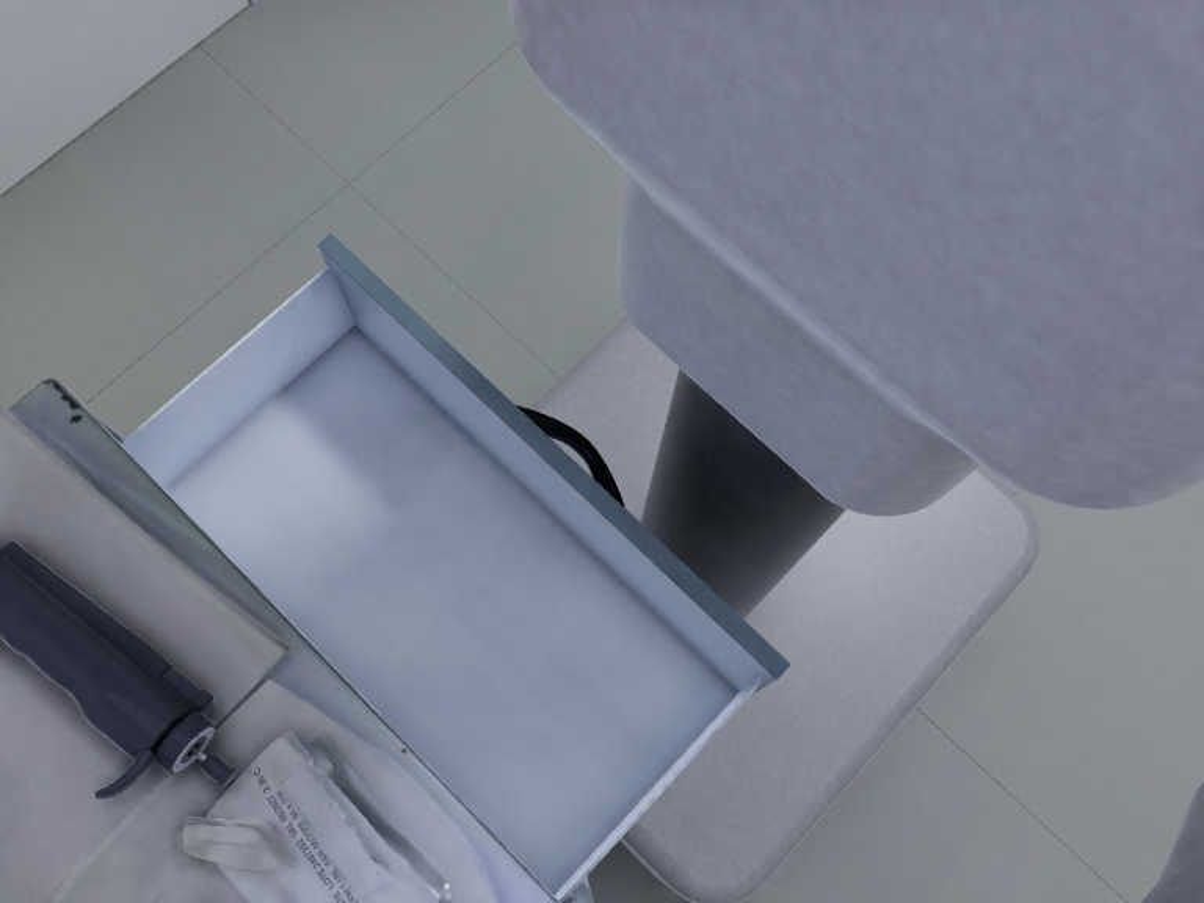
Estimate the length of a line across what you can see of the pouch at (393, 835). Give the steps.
Real size ≈ 9.5 cm
Opposite edges: (312, 740), (445, 896)
Size in the image = √((445 - 312)² + (896 - 740)²) = 205 px
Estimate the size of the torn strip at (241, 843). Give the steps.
Real size ≈ 4.7 cm
Opposite edges: (183, 842), (286, 845)
Size in the image = √((286 - 183)² + (845 - 842)²) = 103 px
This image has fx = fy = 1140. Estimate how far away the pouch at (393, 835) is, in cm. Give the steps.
Depth = focal length × real size / size in the image = 1140 × 9.5 / 205 = 52.8 cm
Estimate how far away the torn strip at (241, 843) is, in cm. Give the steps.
Depth = focal length × real size / size in the image = 1140 × 4.7 / 103 = 52.0 cm
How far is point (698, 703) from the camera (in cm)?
67.2
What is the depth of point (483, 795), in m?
0.653
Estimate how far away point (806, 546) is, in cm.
75.0
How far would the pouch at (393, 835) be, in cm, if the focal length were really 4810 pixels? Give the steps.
Depth = focal length × real size / size in the image = 4810 × 9.5 / 205 = 222.9 cm
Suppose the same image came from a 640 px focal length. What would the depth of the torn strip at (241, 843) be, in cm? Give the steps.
Depth = focal length × real size / size in the image = 640 × 4.7 / 103 = 29.2 cm
